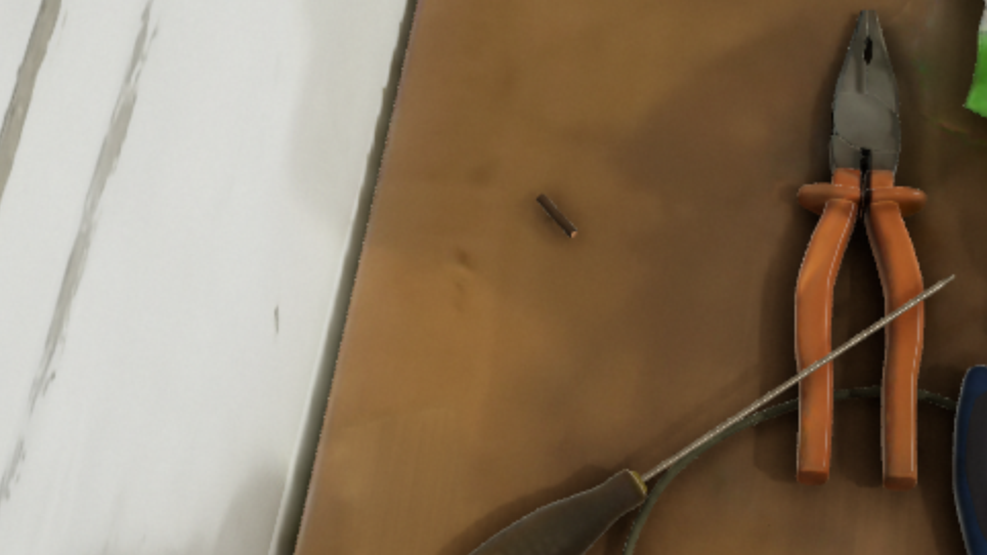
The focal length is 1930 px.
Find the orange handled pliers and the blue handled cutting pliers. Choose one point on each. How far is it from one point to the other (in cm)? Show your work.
Orange handled pliers: pixel (867, 119), depth ≈ 79.2 cm
Blue handled cutting pliers: pixel (977, 496), depth ≈ 72.4 cm
Difference across the image ≈ 15.3 cm
Depth difference = 79.2 - 72.4 = 6.8 cm
Distance = √(difference across the image² + depth difference²) = √(15.3² + 6.8²) = 16.7 cm
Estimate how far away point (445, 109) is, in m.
0.83
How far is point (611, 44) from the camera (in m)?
0.83
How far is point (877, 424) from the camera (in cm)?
76.2
